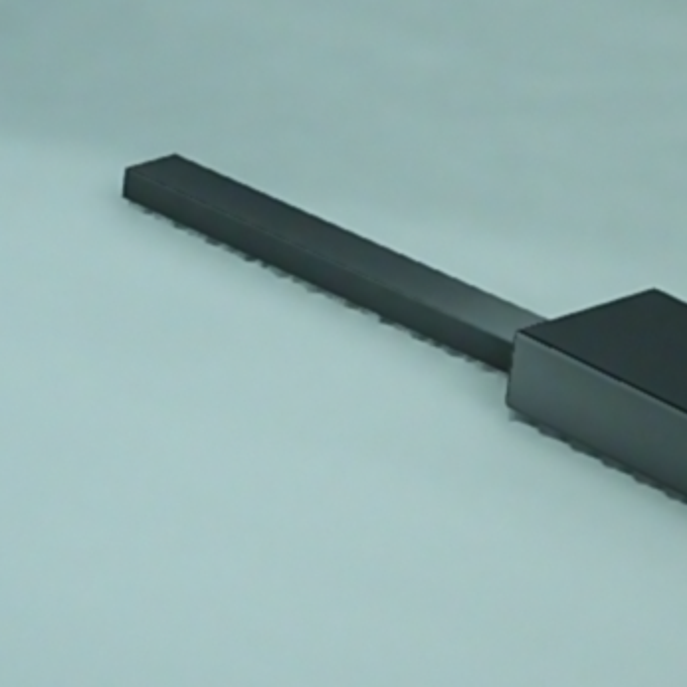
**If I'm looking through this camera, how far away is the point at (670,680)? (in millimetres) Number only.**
438

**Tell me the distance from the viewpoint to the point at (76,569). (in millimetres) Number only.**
446

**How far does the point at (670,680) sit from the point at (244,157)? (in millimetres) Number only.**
138

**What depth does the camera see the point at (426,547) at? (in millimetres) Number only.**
459

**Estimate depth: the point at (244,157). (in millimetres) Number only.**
555

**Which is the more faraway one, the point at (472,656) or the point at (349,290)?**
point at (349,290)

